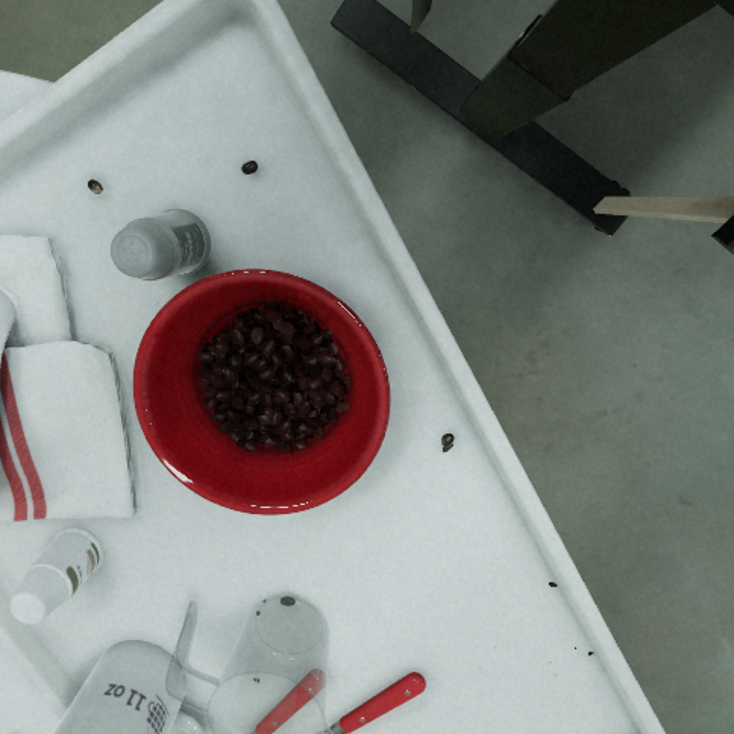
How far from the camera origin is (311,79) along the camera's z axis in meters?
0.311

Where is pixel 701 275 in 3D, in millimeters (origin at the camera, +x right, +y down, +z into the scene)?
(623, -175, 1071)

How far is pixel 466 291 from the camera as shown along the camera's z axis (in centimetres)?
109.9

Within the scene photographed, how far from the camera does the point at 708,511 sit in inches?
48.01

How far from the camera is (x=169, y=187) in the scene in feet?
1.170

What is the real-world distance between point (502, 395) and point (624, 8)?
855 millimetres

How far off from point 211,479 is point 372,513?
127 millimetres

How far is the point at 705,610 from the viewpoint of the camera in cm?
129.3

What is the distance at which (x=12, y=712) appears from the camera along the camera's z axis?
0.512 metres

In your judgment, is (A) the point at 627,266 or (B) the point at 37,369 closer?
(B) the point at 37,369

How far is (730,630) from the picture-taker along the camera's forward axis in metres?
1.305

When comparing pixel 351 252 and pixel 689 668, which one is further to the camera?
pixel 689 668

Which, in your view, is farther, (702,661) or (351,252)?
(702,661)

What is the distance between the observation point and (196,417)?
38.0 centimetres

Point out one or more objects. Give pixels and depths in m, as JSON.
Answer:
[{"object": "clear plastic container", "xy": [267, 658], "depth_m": 0.377}, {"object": "red bowl", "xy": [167, 360], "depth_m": 0.352}, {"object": "striped towel", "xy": [46, 454], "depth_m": 0.398}, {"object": "small grey bottle", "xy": [170, 252], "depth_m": 0.312}]

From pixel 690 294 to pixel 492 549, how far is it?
2.882ft

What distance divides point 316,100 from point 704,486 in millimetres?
1212

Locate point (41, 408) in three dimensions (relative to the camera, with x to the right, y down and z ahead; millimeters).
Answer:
(-236, 30, 385)
